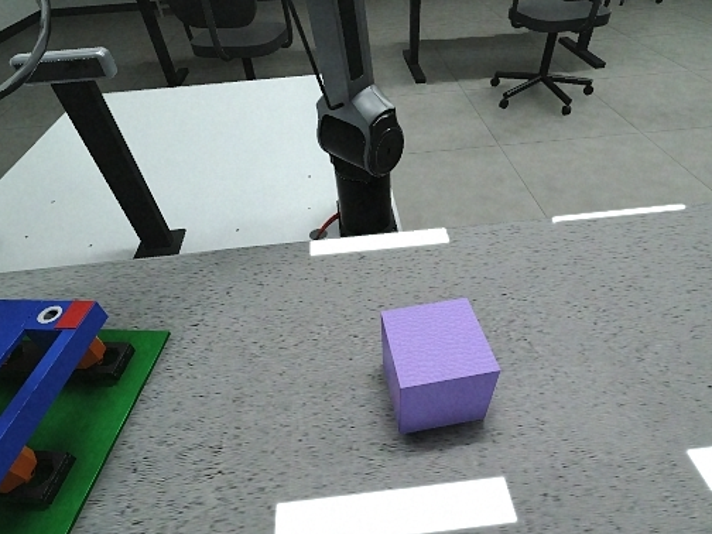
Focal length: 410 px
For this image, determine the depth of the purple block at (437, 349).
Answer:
24.2 cm.
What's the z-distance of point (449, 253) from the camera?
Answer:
39.3 cm.
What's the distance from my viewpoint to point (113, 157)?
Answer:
49.1 cm.
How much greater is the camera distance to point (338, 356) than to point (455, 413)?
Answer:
5.9 cm.
